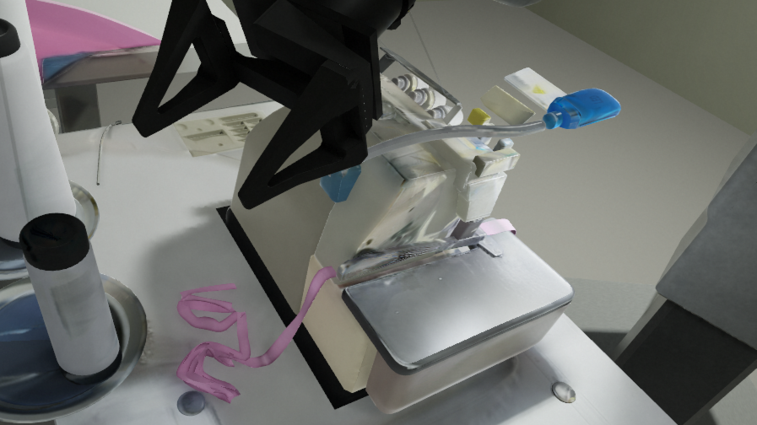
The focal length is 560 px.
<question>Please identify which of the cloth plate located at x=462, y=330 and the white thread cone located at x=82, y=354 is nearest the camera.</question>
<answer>the white thread cone</answer>
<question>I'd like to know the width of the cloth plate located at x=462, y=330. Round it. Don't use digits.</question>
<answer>twelve centimetres</answer>
